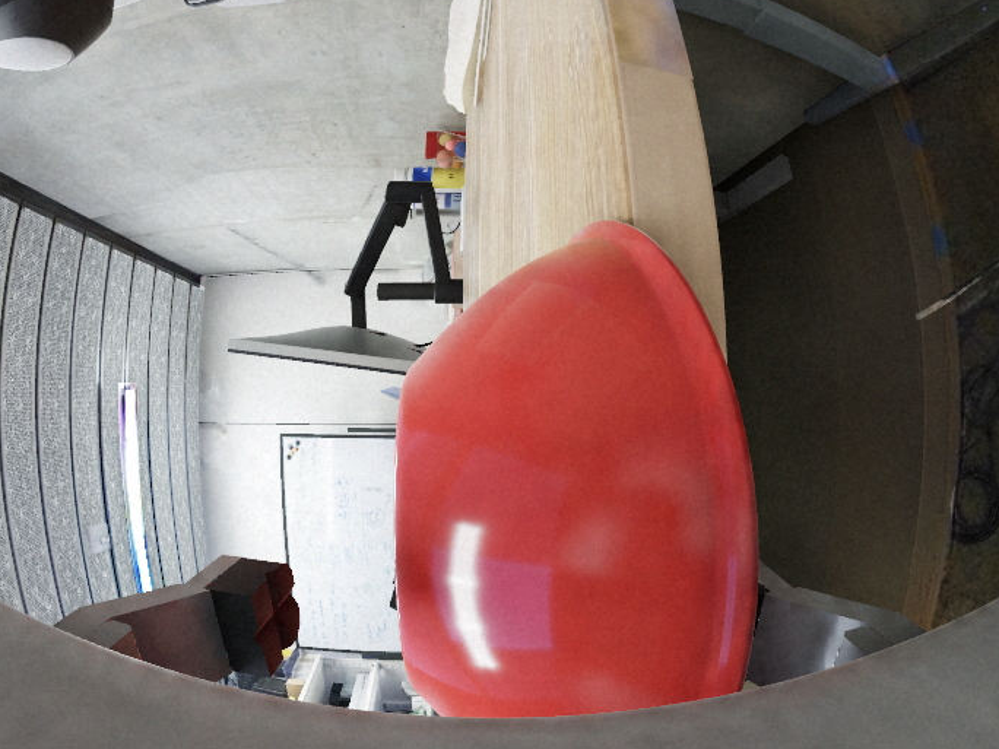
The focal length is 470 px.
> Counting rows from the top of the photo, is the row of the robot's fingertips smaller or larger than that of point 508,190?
The row number is larger for the robot's fingertips.
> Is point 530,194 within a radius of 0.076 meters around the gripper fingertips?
No.
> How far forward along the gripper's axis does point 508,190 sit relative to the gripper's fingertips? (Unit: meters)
0.206 meters ahead.
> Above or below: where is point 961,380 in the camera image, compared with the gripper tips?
In the camera image, point 961,380 is above the gripper tips.
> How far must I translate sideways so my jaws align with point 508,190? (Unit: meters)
Something like 0.009 meters to the right.
